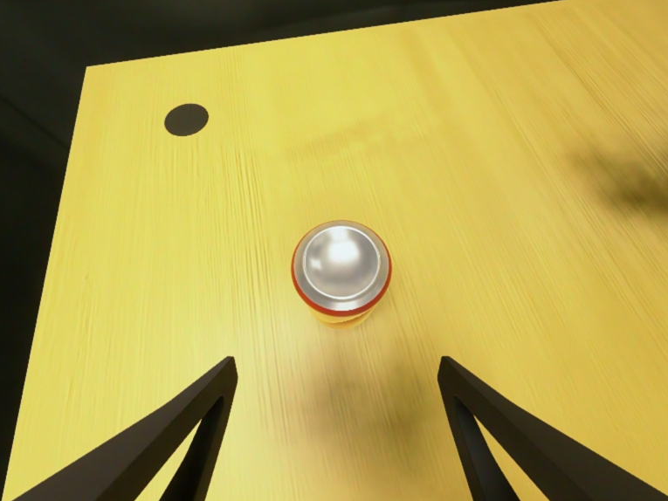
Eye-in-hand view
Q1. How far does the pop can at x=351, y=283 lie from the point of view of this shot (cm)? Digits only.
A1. 16.0

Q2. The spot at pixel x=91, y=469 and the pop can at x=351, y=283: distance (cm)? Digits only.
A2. 12.4

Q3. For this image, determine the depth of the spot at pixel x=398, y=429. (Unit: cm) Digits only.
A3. 22.5

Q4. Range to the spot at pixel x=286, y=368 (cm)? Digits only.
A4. 24.2

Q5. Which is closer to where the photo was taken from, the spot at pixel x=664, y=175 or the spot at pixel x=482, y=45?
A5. spot at pixel x=664, y=175

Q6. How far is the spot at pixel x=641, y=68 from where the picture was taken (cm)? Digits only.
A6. 38.8

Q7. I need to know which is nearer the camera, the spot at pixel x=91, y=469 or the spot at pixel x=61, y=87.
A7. spot at pixel x=91, y=469

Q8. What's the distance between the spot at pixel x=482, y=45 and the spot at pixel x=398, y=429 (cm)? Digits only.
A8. 54.0

